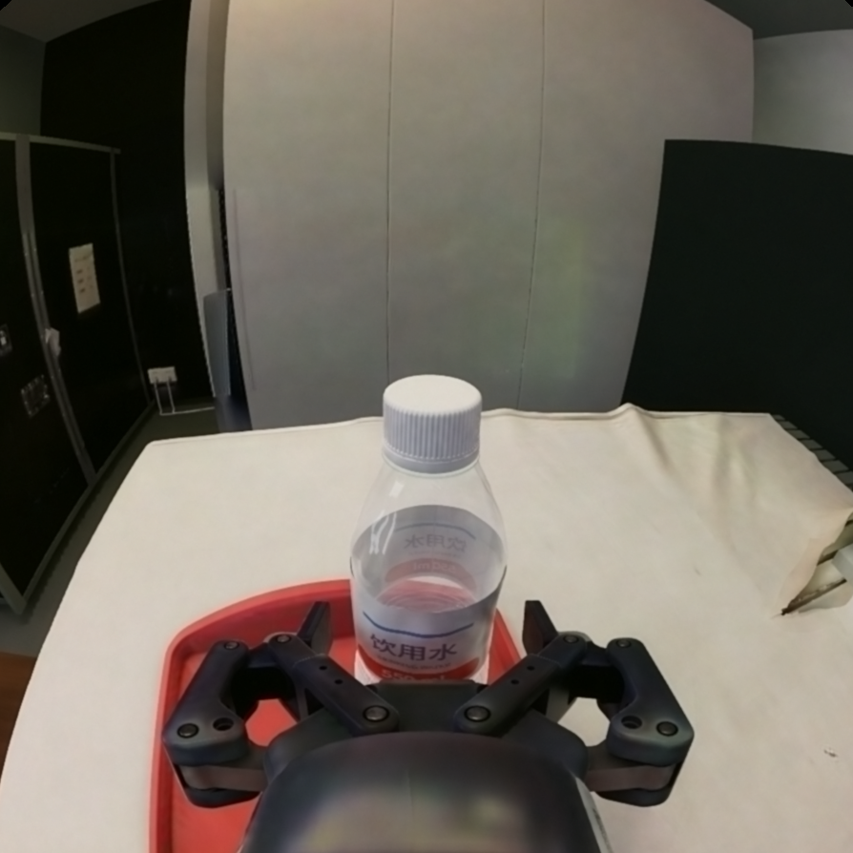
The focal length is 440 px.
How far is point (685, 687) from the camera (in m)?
0.274
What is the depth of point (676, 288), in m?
1.015
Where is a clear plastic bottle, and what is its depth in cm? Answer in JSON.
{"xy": [444, 592], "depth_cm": 14.0}
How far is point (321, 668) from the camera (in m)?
0.120
